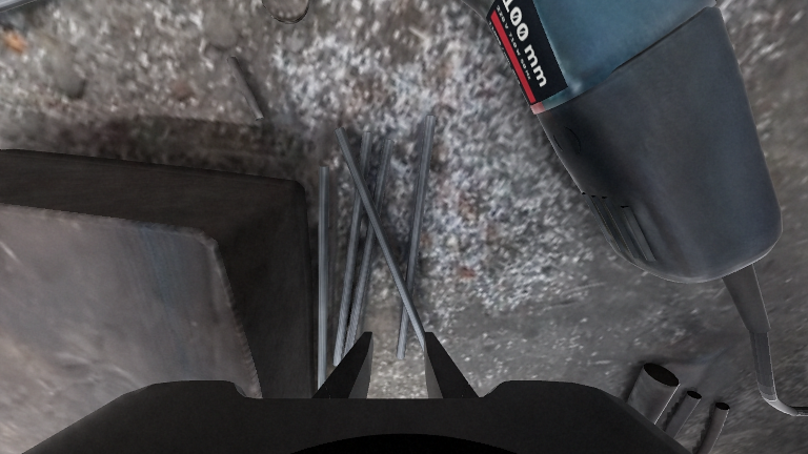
- fingers to the dark power cord how far
1: 34 centimetres
2: 20 centimetres
3: 11 centimetres
- 2
- sideways and vertical correction to aim the gripper at the short steel rod at pixel <429, 123>?
1: right by 2 centimetres and down by 10 centimetres
2: right by 2 centimetres and up by 10 centimetres
- 2
- How big is the gap between the gripper tips and the spot at pixel <75, 165>?
1: 30 centimetres
2: 6 centimetres
3: 10 centimetres
4: 18 centimetres
- 4
- If you want to line up with the spot at pixel <776, 323>, is it a left or a right move?
1: left
2: right
- 2
- Along the line the hand is pointing, how far ahead of the fingertips does the short steel rod at pixel <429, 123> lie?
1: 8 centimetres
2: 3 centimetres
3: 5 centimetres
4: 13 centimetres
- 3
- Distance from the end of the fingers to the spot at pixel <633, 277>, please.
1: 15 centimetres
2: 22 centimetres
3: 31 centimetres
- 1
